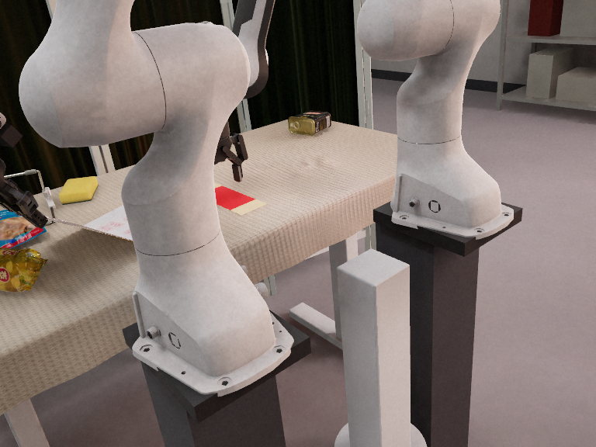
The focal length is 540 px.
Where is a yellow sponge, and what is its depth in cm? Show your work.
Position in the image: (81, 187)
Edges: (59, 193), (97, 187)
Apparent span = sqrt((97 - 59)^2 + (193 - 187)^2) = 38 px
Physical span: about 9.5 cm
Depth = focal length * physical span / apparent span = 540 * 9.5 / 38 = 135.0 cm
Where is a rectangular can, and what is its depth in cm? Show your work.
Position in the image: (317, 124)
Edges: (288, 123), (331, 123)
Apparent span = 331 - 288 = 43 px
Physical span: about 12.7 cm
Depth = focal length * physical span / apparent span = 540 * 12.7 / 43 = 159.5 cm
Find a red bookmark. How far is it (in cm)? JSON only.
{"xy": [234, 203], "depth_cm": 115.9}
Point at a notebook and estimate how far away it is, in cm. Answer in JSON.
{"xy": [120, 226], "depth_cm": 110.0}
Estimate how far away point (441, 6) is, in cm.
81.8
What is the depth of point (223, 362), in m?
0.632
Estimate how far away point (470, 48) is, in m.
0.869
